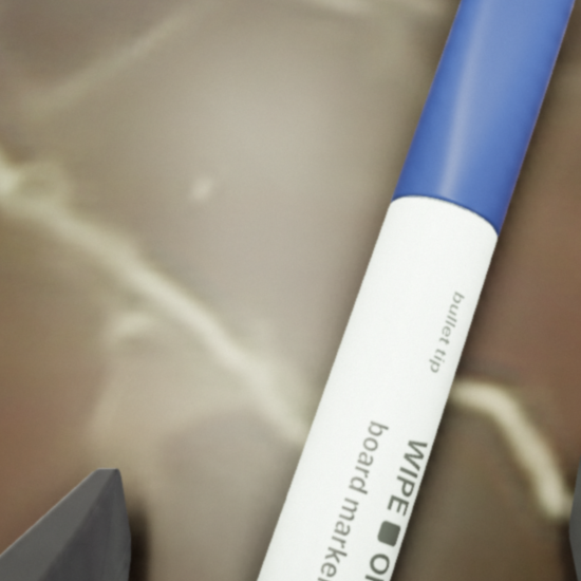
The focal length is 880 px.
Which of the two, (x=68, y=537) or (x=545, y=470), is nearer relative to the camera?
(x=68, y=537)

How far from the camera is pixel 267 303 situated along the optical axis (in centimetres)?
12.9

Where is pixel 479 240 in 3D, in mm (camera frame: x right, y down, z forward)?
(25, -7, 116)

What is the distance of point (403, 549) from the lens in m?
0.121

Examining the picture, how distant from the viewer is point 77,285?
131 millimetres

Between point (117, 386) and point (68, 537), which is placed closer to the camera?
point (68, 537)

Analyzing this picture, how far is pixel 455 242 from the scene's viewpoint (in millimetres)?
115

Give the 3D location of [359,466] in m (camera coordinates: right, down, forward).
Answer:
(0.008, 0.021, 0.108)

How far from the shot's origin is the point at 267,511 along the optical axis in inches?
4.82

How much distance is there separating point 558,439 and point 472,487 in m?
0.014

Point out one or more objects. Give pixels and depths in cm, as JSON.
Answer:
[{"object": "blue marker cap", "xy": [526, 12], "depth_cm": 12.2}]

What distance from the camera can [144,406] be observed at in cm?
12.6

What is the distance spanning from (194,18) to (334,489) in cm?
7.9

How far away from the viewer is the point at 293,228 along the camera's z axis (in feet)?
0.433

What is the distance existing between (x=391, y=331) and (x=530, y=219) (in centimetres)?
3.4

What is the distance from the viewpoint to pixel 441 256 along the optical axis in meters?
0.114

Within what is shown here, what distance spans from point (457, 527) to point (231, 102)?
71 mm

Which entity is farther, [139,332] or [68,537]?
[139,332]
